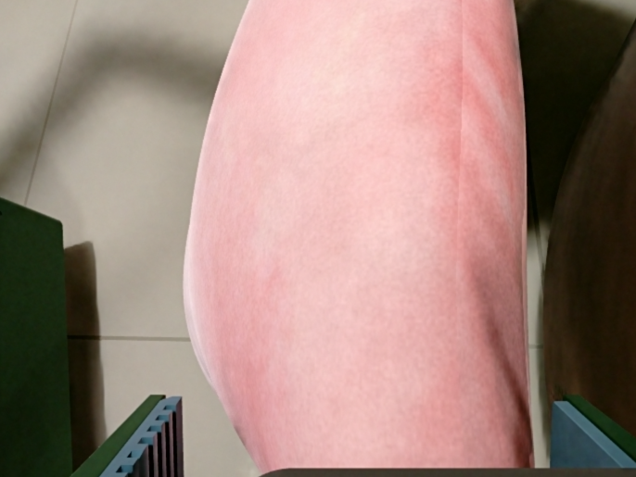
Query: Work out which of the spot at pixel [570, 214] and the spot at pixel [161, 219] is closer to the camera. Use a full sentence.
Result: Between the spot at pixel [570, 214] and the spot at pixel [161, 219], the one more in the foreground is the spot at pixel [570, 214].
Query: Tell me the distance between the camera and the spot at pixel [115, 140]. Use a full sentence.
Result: In camera coordinates, the spot at pixel [115, 140] has a depth of 22.3 inches.
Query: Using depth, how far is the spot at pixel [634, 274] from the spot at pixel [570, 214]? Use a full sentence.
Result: The distance from the spot at pixel [634, 274] to the spot at pixel [570, 214] is 5.4 inches.
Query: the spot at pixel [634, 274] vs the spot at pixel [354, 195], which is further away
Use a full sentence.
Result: Of the spot at pixel [634, 274] and the spot at pixel [354, 195], the more remote from the camera is the spot at pixel [634, 274].
